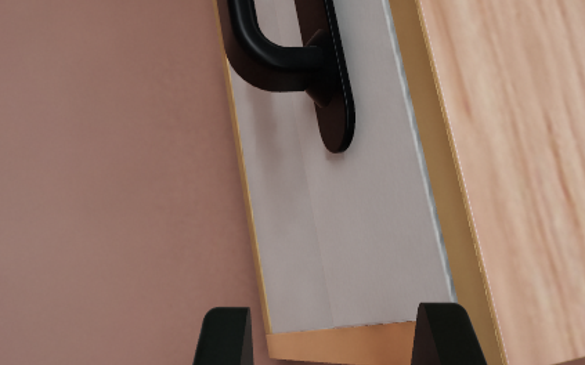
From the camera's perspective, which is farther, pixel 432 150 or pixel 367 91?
pixel 367 91

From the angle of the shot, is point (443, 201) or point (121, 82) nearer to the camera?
point (443, 201)

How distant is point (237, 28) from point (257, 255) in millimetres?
162

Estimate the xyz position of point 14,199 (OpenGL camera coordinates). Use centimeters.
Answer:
(-14.2, -0.9, -28.9)

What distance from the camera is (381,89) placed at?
5.83 inches

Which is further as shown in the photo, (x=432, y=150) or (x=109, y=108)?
(x=109, y=108)

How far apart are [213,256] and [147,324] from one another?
0.162ft

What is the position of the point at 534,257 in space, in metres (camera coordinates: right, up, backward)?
(0.052, -0.016, -0.118)

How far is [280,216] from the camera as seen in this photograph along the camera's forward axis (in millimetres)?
256

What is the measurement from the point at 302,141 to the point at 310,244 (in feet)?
0.132

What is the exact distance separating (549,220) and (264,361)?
21.1cm

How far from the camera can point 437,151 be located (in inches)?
4.96

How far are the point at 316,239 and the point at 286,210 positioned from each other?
0.117ft

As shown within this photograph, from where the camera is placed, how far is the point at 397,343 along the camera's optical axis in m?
0.154

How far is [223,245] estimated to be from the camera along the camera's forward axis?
31.1cm

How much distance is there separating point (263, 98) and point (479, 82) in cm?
14.9

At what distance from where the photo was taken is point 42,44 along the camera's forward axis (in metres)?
0.315

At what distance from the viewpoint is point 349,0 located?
162 mm

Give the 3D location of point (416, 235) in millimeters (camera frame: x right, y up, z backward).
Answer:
(31, -13, -137)

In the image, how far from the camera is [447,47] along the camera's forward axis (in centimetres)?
12.7

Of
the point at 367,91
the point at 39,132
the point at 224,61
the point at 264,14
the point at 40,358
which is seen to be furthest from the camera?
the point at 224,61

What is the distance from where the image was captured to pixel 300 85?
0.582 ft

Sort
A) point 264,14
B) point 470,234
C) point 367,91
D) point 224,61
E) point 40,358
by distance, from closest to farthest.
point 470,234
point 367,91
point 264,14
point 40,358
point 224,61
